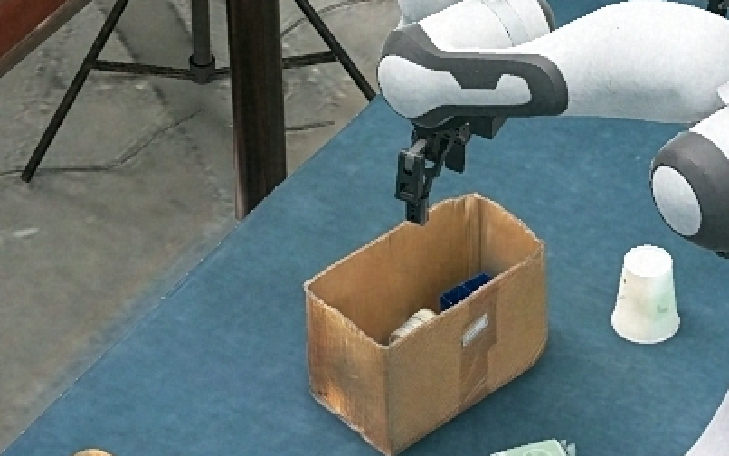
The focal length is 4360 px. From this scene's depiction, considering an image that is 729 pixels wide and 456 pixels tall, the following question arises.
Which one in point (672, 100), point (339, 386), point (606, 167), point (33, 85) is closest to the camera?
point (672, 100)

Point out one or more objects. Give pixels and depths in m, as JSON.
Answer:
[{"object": "white cup", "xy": [646, 324], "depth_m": 4.708}, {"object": "cardboard box", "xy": [407, 368], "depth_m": 4.526}]

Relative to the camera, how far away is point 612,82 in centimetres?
395.8

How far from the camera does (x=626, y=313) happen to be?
15.457 ft

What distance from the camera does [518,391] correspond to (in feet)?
15.30

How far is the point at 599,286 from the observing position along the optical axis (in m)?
4.79

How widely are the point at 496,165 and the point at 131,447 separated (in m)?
0.61

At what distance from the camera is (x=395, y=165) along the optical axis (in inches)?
195.09

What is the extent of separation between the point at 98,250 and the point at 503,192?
1.20 m

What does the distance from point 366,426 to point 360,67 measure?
5.791ft

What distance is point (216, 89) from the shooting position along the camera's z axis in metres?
6.27

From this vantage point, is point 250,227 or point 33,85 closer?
point 250,227

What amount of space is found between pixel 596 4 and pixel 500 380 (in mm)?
689

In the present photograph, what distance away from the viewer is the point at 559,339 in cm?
472.7

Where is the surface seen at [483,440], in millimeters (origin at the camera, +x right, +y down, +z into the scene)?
(126, 224, 4606)

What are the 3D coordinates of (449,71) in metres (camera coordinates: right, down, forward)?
(0.080, -0.146, 4.084)

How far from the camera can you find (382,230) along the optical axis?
486.8 centimetres

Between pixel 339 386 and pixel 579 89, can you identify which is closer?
pixel 579 89
